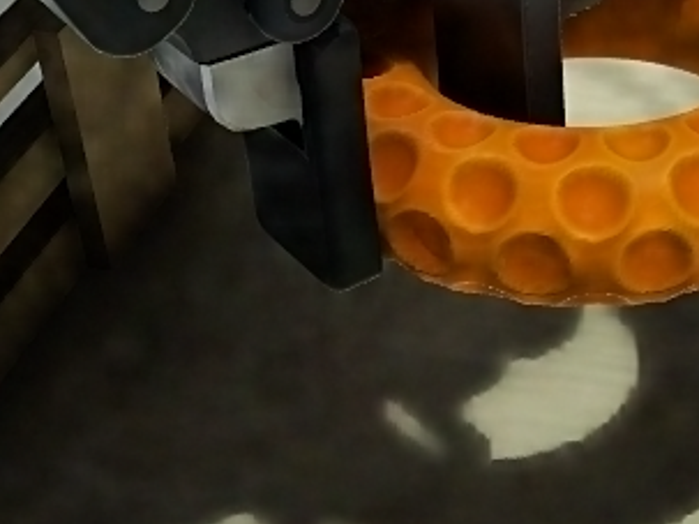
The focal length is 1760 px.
What's the z-distance of pixel (35, 439) from the camera? I need it in cm. 30.7cm
How far is pixel (241, 125) from me, looking through this camera? I need it in cm. 21.1cm
Less than 20cm between the lens and pixel (374, 81)? no
Of pixel (370, 98) and pixel (118, 391), which sits deeper in the scene? pixel (118, 391)
Does the gap between the lens and pixel (337, 148) exceed 33cm? no
Can you measure pixel (100, 241) to pixel (374, 81)? I need it in cm. 11.7cm
distance from camera to pixel (100, 241)? I need it in cm. 33.9cm
